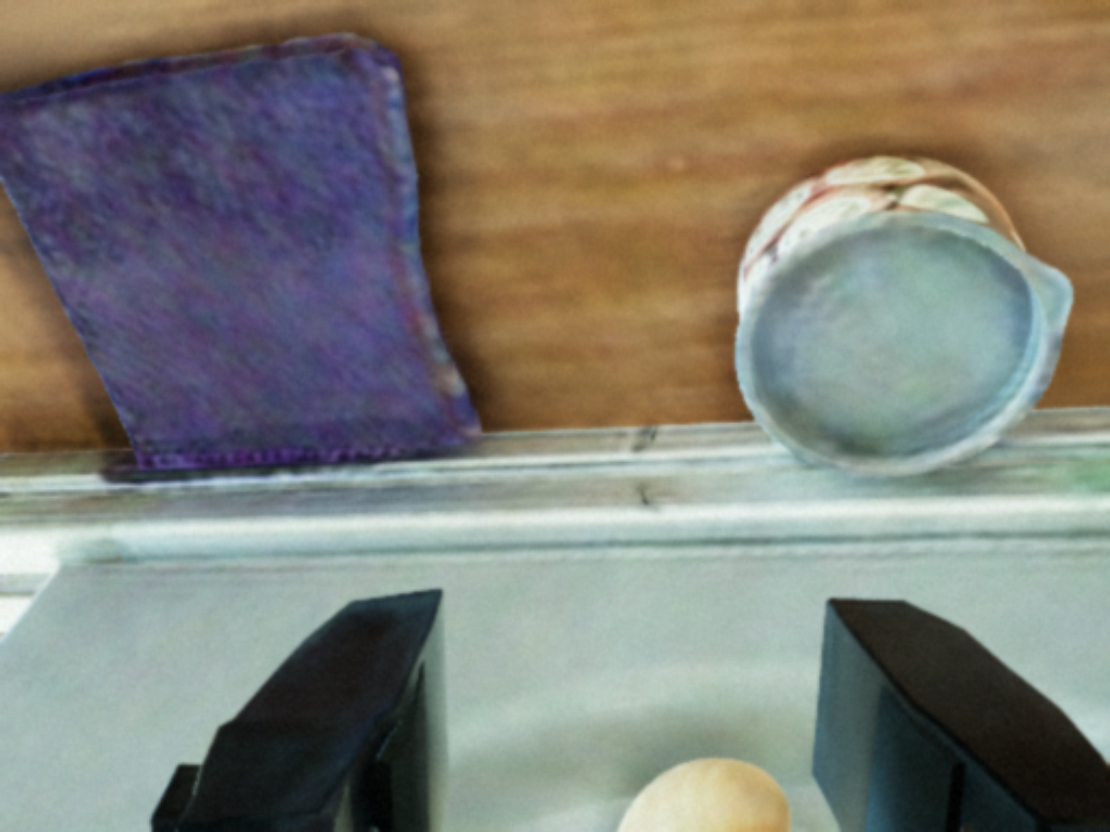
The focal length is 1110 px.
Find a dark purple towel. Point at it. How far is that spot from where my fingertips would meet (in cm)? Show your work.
Where the fingertips would meet: pixel (637, 685), depth ≈ 13.9 cm
Dark purple towel: pixel (295, 235), depth ≈ 26.4 cm
Ahead = object depth - fingertip depth = 26.4 - 13.9 = 12.5 cm
Right of the fingertips ≈ -7.2 cm
Down from the fingertips ≈ -7.7 cm
Straight-line distance = √(ahead² + right² + down²) = √(12.5² + (-7.2)² + (-7.7)²) = 16.4 cm
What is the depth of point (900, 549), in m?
0.253
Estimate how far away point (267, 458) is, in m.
0.305
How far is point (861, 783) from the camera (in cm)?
12.4
